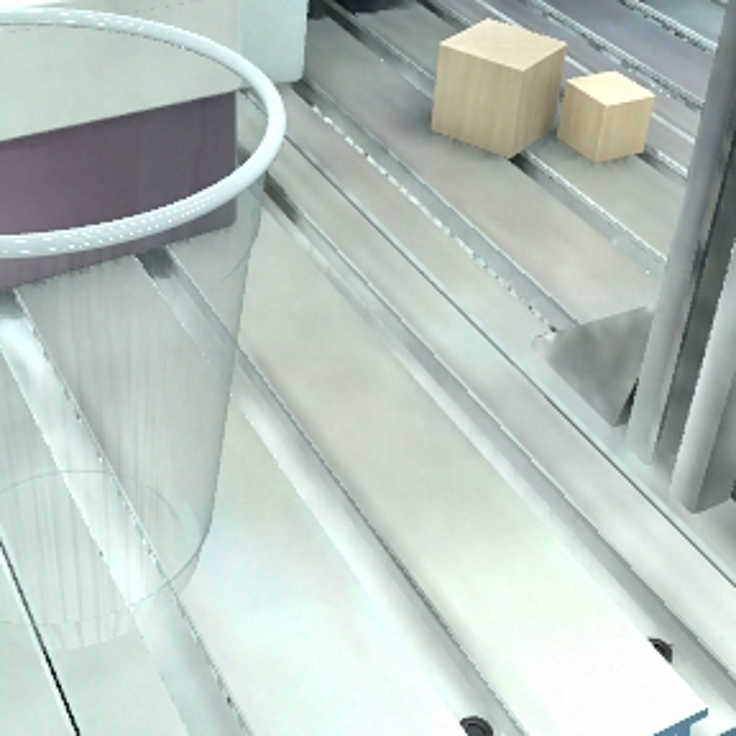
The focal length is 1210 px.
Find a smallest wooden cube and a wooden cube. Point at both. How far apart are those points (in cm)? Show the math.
Smallest wooden cube: at (609, 98), depth ≈ 36.0 cm
Wooden cube: at (499, 90), depth ≈ 35.6 cm
Offset in the image plane ≈ 3.3 cm
Depth offset = 36.0 - 35.6 = 0.4 cm
Distance = √(offset in the image plane² + depth offset²) = √(3.3² + 0.4²) = 3.3 cm
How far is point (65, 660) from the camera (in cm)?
20.3
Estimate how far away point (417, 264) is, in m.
0.315
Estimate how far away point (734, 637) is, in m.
0.220
